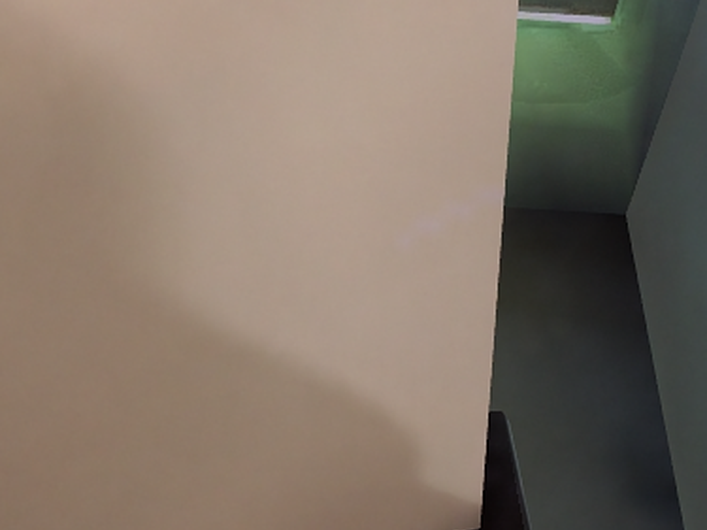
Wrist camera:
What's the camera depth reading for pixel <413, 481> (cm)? 9.5 cm.
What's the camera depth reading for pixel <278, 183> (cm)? 7.8 cm.
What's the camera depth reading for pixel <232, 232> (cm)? 7.9 cm.
